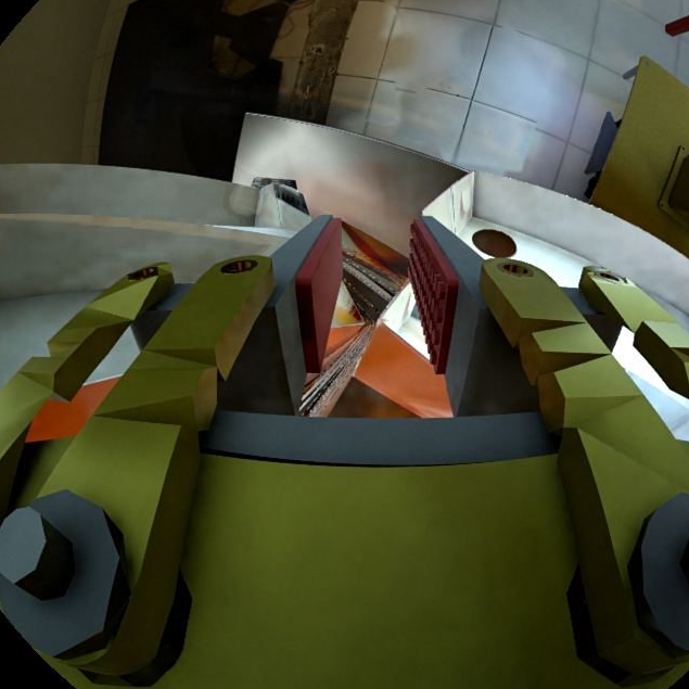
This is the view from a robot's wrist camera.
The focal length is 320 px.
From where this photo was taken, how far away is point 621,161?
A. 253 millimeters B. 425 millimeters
B. 425 millimeters
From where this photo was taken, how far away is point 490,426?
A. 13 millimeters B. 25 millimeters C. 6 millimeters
B. 25 millimeters
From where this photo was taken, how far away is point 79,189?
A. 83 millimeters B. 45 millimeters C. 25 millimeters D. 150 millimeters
D. 150 millimeters
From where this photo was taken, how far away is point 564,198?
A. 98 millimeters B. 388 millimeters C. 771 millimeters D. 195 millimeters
D. 195 millimeters
